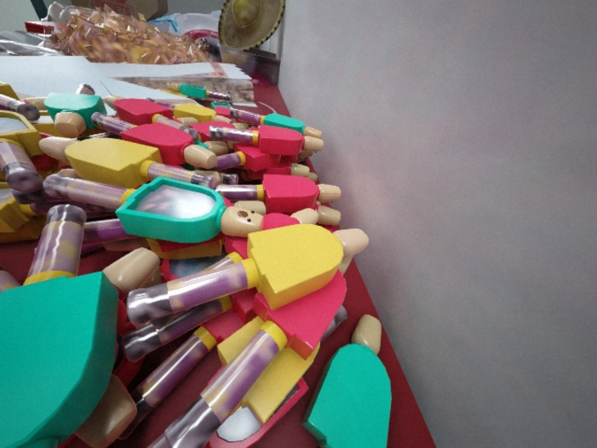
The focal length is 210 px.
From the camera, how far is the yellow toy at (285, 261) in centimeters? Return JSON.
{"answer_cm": 15.4}

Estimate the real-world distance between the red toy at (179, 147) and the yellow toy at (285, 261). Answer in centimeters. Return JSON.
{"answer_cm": 21.3}

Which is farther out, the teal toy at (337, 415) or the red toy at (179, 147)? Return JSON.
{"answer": "red toy"}

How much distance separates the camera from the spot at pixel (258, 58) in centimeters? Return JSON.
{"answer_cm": 103.8}

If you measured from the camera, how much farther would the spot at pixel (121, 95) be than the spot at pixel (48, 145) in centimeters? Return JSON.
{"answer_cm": 32.7}

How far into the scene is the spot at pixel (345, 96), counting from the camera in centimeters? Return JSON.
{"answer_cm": 34.4}

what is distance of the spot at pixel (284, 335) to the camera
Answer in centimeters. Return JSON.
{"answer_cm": 14.5}

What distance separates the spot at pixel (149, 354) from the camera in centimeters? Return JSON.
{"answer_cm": 18.3}

